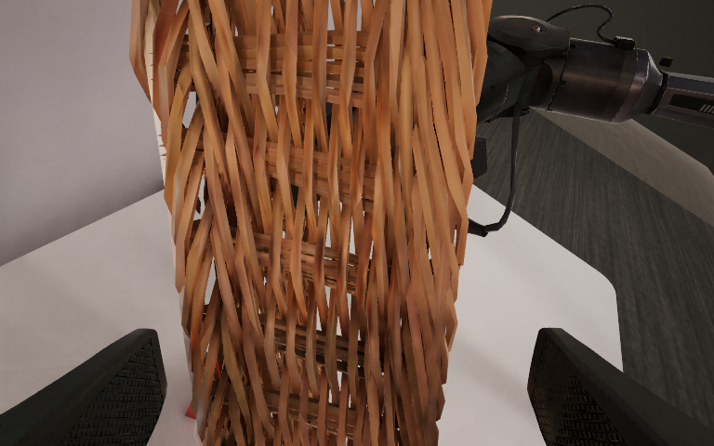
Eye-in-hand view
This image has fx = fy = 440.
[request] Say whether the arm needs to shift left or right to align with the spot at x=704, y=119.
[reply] Looks like right.
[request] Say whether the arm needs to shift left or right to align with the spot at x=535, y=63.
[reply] Looks like right.
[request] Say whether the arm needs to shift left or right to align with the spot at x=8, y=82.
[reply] Looks like left.
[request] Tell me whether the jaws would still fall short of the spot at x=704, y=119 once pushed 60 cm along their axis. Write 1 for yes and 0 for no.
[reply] 0
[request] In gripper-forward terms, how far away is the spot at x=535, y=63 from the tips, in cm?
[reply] Roughly 25.9 cm.
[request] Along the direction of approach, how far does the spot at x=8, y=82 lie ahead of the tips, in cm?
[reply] The spot at x=8, y=82 is 24.8 cm ahead.
